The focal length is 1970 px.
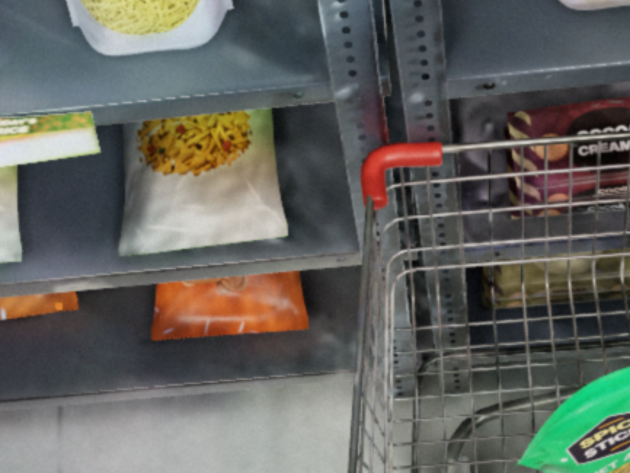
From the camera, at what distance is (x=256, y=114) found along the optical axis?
2.032m

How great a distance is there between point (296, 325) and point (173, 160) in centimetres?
40.8

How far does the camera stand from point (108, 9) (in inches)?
64.03

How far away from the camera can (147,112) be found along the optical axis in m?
1.699

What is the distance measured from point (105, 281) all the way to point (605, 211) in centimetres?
52.4

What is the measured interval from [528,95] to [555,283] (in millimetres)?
309

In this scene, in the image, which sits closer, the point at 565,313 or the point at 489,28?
the point at 489,28

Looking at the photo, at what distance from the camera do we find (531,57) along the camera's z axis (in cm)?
166.9

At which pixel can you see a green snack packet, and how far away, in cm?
(587, 441), 173.3 cm

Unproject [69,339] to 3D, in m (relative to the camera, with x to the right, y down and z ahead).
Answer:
(-0.303, 0.127, 2.428)

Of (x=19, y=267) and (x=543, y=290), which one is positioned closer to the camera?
(x=19, y=267)

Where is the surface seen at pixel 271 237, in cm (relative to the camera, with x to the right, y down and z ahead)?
(-4.4, 0.1, 199.4)

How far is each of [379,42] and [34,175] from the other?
55.5cm

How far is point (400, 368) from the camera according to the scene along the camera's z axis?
2.370 metres

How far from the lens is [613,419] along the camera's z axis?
1.720 meters

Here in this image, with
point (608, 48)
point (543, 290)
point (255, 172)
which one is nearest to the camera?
point (608, 48)

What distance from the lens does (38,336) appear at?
2.434 meters

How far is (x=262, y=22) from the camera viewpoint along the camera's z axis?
1697 mm
